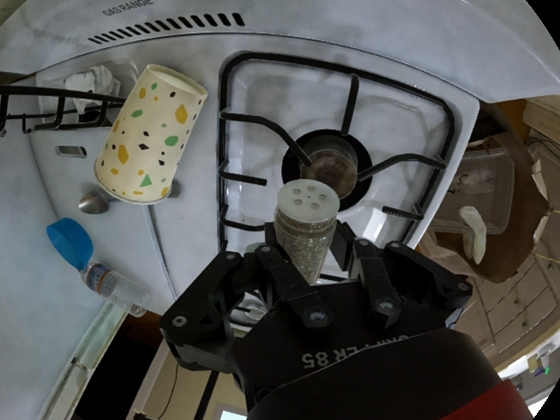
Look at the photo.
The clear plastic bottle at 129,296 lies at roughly 0.364 meters from the camera.
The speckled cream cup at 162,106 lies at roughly 0.150 meters from the camera.
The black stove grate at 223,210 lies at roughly 0.264 meters from the camera.
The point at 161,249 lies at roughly 0.380 meters from the camera.
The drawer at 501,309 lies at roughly 0.853 meters from the camera.
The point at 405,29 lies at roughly 0.099 meters from the camera.
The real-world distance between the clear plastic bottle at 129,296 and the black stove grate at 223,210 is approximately 0.293 meters.
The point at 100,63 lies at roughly 0.181 meters from the camera.
